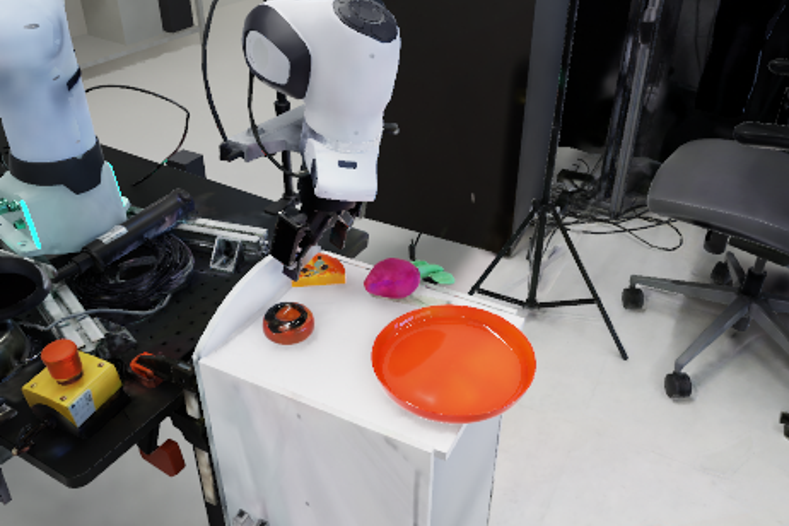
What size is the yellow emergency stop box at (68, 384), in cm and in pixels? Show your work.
Real size ≈ 11.4 cm
Edge pixels: (41, 354), (104, 425)
Apparent size = sqrt((104 - 41)^2 + (425 - 354)^2) = 95 px
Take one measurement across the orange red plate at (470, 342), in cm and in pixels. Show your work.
Real size ≈ 18.3 cm
Edge pixels: (372, 363), (535, 363)
Apparent size = 535 - 372 = 163 px
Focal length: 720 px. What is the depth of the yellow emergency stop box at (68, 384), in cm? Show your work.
Distance from the camera = focal length * real size / apparent size = 720 * 11.4 / 95 = 86.4 cm
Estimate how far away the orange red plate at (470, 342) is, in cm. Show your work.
Distance from the camera = focal length * real size / apparent size = 720 * 18.3 / 163 = 80.8 cm
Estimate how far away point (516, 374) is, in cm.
79.9
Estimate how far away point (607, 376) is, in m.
1.991
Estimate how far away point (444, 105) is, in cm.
228.3
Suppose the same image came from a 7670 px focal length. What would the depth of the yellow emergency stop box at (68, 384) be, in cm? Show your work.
Distance from the camera = focal length * real size / apparent size = 7670 * 11.4 / 95 = 920.4 cm
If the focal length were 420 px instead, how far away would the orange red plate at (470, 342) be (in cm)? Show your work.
Distance from the camera = focal length * real size / apparent size = 420 * 18.3 / 163 = 47.2 cm
